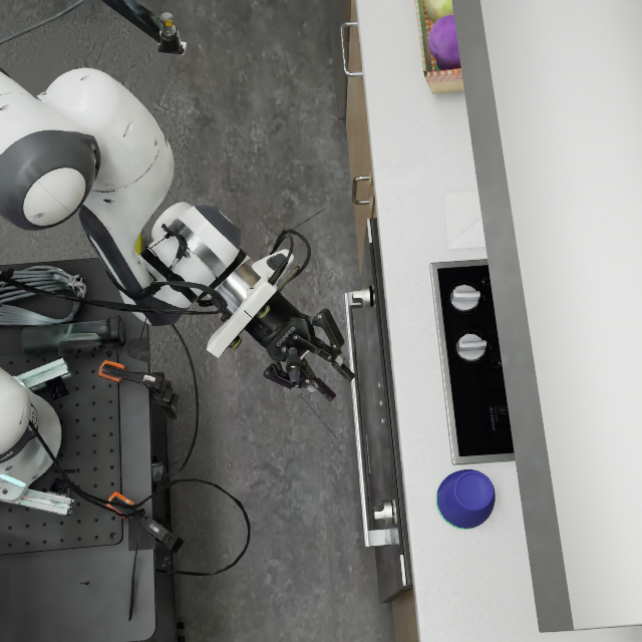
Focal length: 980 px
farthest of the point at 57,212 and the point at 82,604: the point at 82,604
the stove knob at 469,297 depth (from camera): 1.4m
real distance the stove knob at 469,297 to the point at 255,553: 1.0m
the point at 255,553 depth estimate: 2.2m
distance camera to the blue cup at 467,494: 1.3m
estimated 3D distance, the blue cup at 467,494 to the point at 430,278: 0.3m
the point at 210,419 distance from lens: 2.3m
